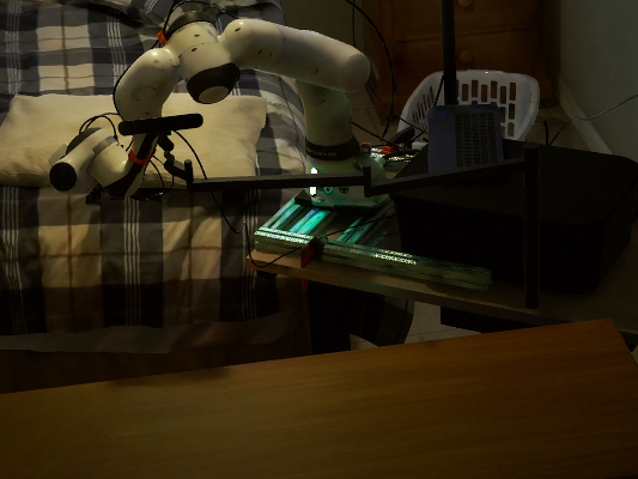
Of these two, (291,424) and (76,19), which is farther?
(76,19)

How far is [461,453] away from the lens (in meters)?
3.385

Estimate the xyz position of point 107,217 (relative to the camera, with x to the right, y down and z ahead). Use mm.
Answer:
(-534, -56, 4727)

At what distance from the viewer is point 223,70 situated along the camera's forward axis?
13.523 ft

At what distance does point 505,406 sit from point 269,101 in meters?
1.872

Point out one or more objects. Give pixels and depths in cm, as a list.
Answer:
- laundry basket (529, 113): 603.5 cm

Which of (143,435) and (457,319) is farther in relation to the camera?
(457,319)

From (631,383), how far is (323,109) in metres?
1.159

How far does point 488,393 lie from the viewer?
11.648ft

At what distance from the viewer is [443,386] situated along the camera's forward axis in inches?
140.95

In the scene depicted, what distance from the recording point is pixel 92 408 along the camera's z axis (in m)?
3.574

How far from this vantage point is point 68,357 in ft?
15.930

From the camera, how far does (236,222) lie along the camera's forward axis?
4.752 metres

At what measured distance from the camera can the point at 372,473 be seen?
10.974 feet

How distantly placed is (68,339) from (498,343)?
1511 millimetres

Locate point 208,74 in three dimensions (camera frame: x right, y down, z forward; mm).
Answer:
(-241, -360, 4110)

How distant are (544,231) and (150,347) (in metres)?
1.278

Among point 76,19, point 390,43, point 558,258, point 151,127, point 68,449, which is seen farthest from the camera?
point 390,43
